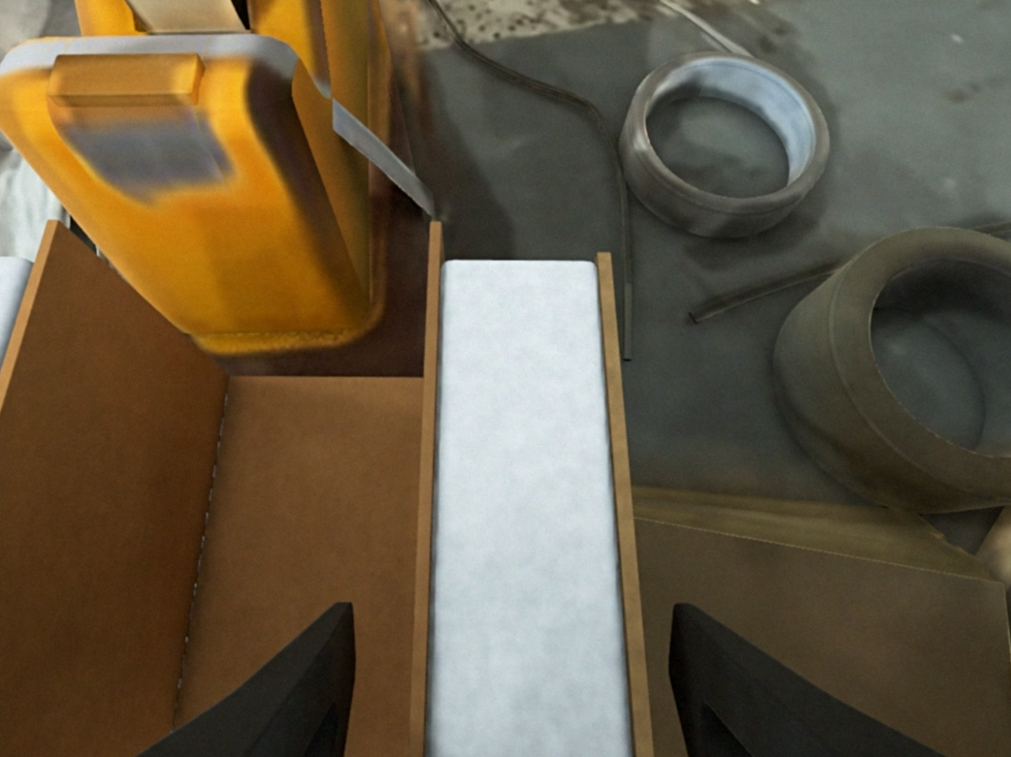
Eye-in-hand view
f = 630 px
the clear tape roll seen at column 760, row 83 width across (centimeters) ... 9
distance from the brown cardboard seen at column 625, row 506 to the brownish tape roll seen at column 878, row 460 (centimeters) ... 18
